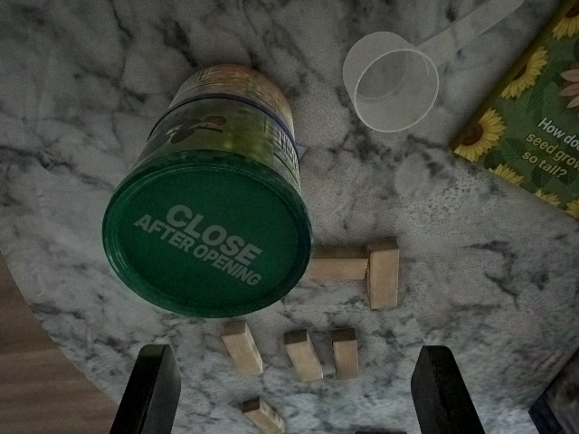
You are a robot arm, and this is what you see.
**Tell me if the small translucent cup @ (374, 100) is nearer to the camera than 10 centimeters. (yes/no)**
no

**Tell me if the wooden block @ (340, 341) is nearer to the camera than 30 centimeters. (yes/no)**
no

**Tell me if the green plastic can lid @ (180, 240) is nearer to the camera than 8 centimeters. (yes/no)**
no

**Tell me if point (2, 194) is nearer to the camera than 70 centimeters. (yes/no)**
yes

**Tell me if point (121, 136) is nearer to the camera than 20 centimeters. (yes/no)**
no

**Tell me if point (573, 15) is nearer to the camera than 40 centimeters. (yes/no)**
yes

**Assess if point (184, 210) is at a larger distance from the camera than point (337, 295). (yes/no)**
no

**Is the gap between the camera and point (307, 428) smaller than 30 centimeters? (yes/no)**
no

